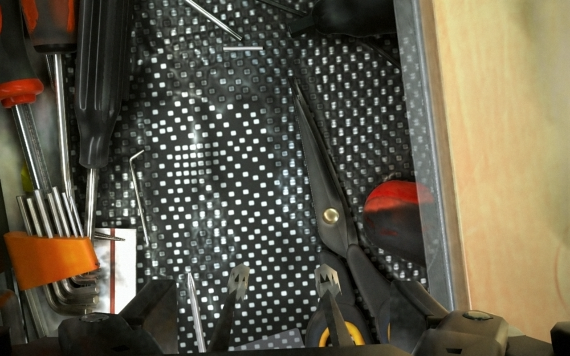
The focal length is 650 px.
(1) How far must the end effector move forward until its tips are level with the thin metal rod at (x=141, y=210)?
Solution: about 17.5 centimetres
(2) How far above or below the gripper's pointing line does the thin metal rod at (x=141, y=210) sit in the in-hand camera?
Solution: 0.2 centimetres up
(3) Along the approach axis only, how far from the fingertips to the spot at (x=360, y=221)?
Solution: about 17.6 centimetres
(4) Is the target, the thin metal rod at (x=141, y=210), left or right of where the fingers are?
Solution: left
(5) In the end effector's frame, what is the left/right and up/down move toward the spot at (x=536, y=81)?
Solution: 8.2 centimetres to the right / 6.1 centimetres up
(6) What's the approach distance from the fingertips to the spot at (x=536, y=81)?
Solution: about 5.2 centimetres
